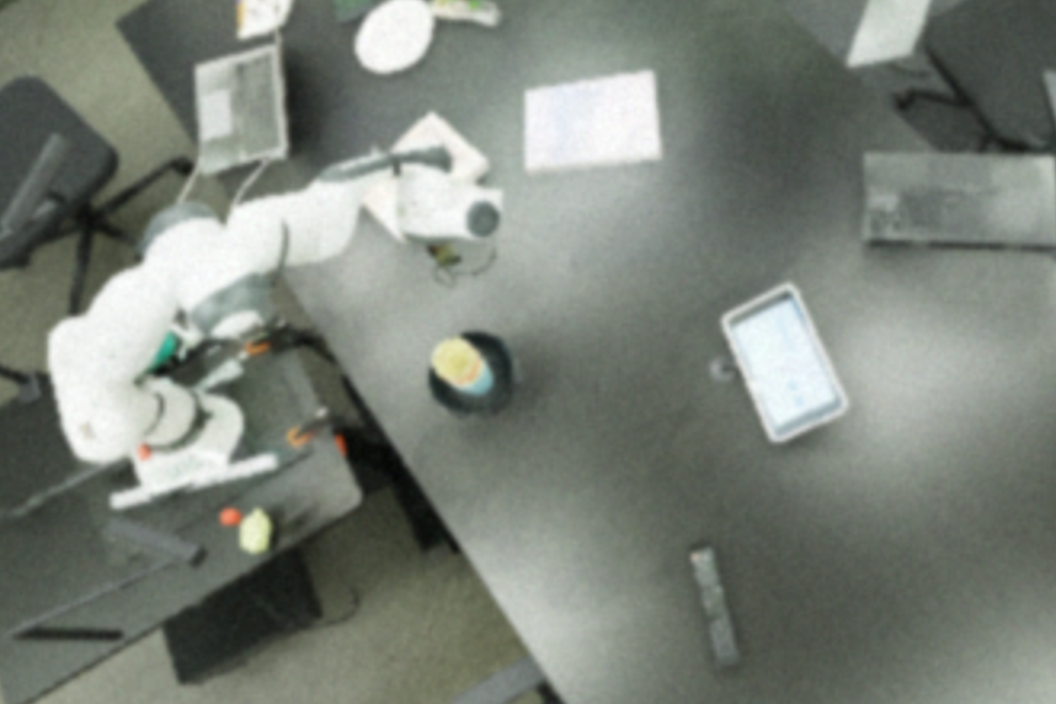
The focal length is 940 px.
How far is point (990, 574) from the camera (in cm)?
163.3
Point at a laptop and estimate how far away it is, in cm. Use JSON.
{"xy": [1019, 209], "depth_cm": 183.8}
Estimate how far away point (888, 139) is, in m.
1.947
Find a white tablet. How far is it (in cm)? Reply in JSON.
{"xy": [769, 324], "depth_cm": 177.6}
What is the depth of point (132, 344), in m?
1.377
